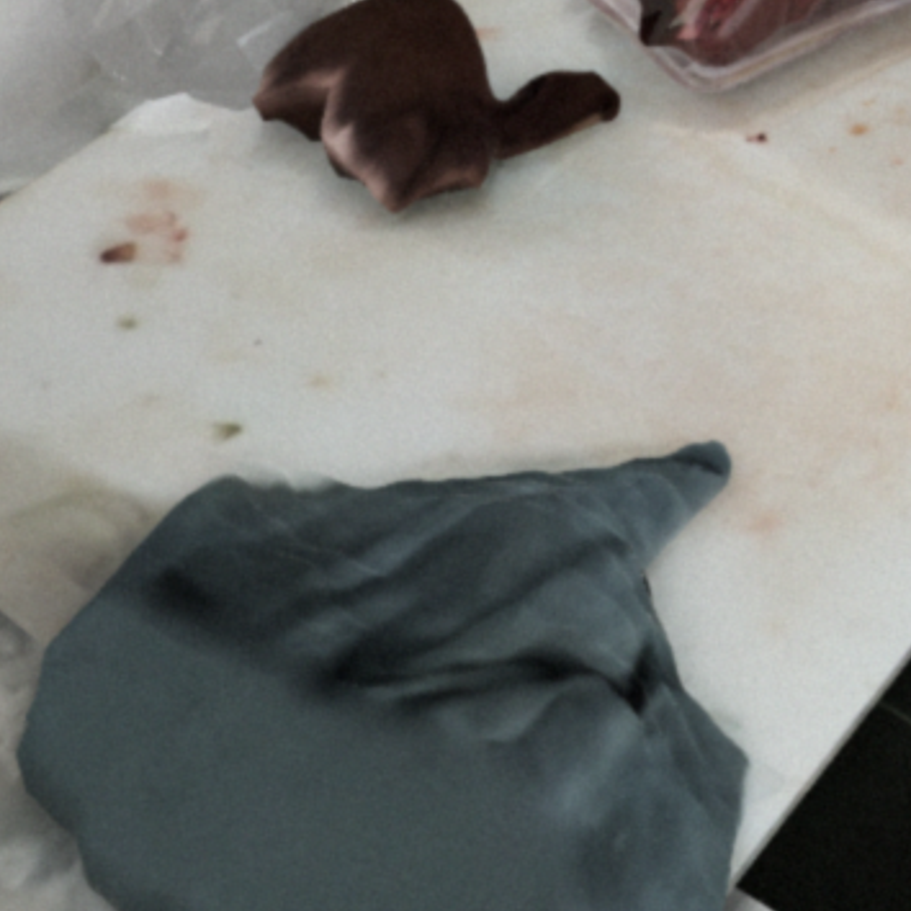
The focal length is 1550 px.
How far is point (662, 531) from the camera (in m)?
0.701
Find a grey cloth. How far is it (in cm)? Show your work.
Position in the image: (497, 685)
Endpoints: (20, 774), (740, 746)
Apparent span = √((740 - 20)² + (774 - 746)²) = 721 px
Physical span ≈ 29.5 cm
Distance = focal length · physical span / apparent span = 1550 · 29.5 / 721 = 63.4 cm
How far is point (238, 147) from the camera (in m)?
0.829
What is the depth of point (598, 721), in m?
0.610
